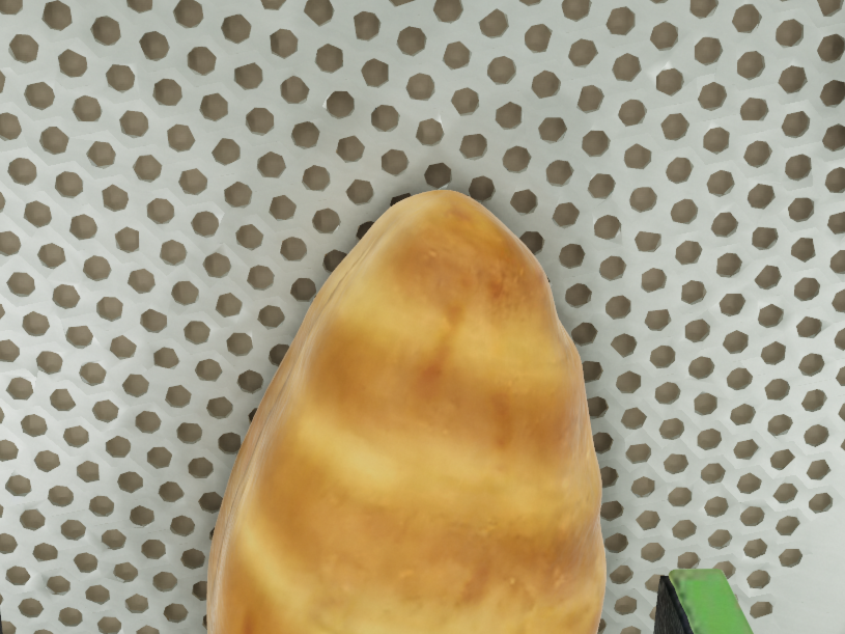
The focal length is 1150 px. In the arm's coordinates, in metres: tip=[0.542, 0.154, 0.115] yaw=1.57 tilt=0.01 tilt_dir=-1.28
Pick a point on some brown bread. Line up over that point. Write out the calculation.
Brown bread: at (453, 436)
Going straight down, the gripper lands at: (329, 469)
Gap right in the picture ~ 0.019 m
Gap up in the picture ~ 0.008 m
Picture right, in the arm's axes = (cos(yaw), sin(yaw)) = (cos(1.57), sin(1.57)) = (0.001, 1.000)
Picture up, in the arm's axes = (-sin(yaw), cos(yaw)) = (-1.000, 0.001)
Move = gap right * picture right + gap up * picture up = 0.019 * (0.001, 1.000) + 0.008 * (-1.000, 0.001) = (-0.008, 0.019) m
Goal = tip + move = (0.542, 0.154) + (-0.008, 0.019) = (0.534, 0.173) m
Distance to move = sqrt((-0.008)**2 + 0.019**2) = 0.021 m
Lined up before the move (within 0.02 m)? 0.021 >= 0.02, so no
